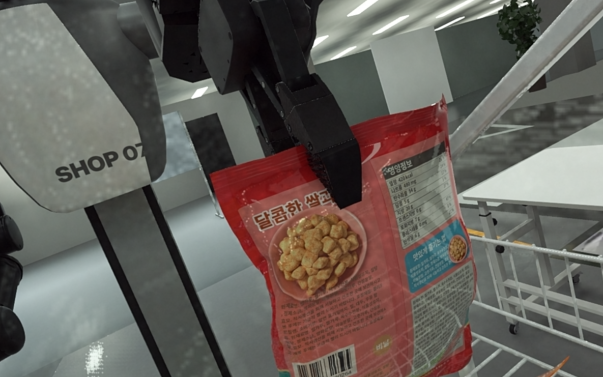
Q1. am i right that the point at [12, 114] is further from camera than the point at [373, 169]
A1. Yes.

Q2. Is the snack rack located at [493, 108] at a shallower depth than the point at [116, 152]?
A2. Yes.

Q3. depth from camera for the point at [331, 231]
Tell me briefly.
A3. Somewhere near 22.1 cm.

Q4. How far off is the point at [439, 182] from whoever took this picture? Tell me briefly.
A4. Depth: 27.2 cm.

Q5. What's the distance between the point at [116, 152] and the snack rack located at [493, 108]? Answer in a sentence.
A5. My estimate is 60.6 cm.

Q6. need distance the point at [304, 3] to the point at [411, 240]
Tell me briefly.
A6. Roughly 16.8 cm.

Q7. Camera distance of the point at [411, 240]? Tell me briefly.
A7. Approximately 25.0 cm.

